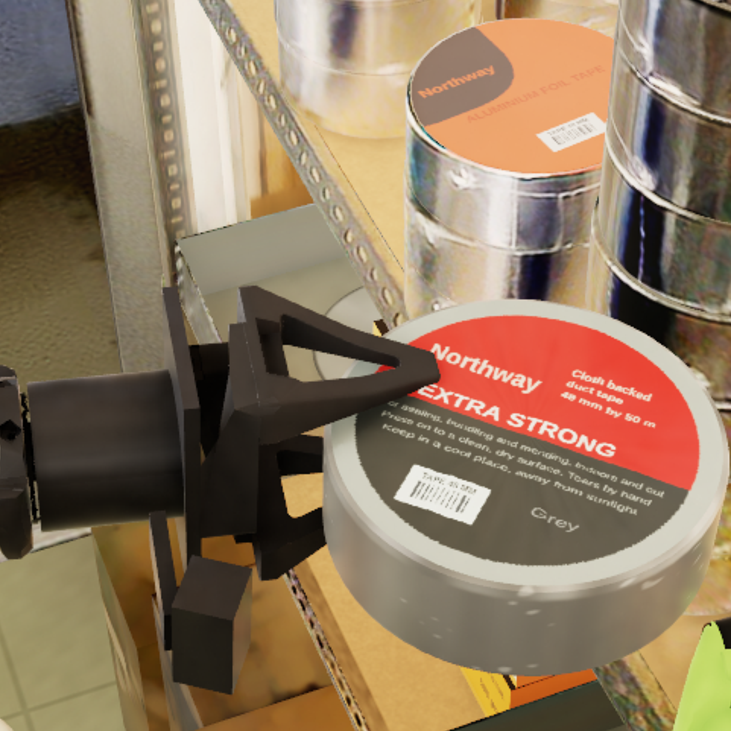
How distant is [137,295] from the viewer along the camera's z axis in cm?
228.5

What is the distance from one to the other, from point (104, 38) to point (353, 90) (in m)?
0.90

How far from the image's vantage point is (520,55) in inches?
40.13

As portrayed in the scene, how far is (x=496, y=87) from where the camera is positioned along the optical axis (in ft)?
3.28

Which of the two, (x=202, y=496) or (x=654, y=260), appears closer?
(x=202, y=496)

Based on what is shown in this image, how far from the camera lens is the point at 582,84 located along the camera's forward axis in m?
1.00

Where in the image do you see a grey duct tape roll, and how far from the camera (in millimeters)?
(567, 439), 714 millimeters

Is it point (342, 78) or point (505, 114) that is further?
point (342, 78)

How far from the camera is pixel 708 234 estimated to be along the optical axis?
0.78 m

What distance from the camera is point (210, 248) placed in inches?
71.16

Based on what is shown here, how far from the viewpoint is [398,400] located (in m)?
0.73

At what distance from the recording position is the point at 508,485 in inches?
27.50

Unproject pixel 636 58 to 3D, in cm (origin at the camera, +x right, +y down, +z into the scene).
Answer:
(10.6, -12.1, 75.9)

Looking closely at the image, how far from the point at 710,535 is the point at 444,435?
0.339ft

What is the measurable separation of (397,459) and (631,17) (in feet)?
0.65

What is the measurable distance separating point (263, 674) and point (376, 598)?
1.09m

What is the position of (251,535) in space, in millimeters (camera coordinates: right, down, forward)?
(-45, 67, 764)

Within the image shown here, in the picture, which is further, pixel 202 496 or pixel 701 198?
pixel 701 198
